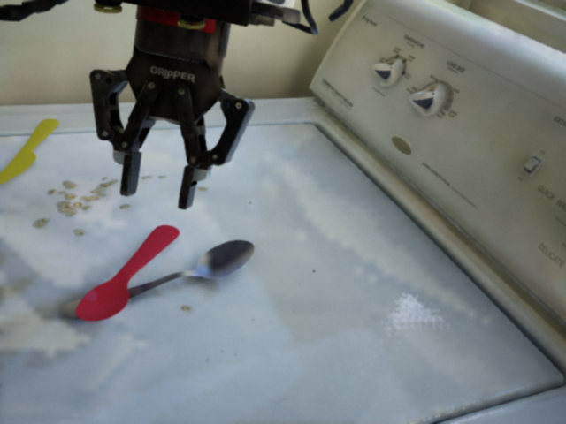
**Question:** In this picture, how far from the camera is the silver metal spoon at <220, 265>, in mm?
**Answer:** 529

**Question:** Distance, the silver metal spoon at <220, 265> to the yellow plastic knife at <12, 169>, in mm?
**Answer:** 275

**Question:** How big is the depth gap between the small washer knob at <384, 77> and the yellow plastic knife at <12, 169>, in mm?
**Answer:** 137

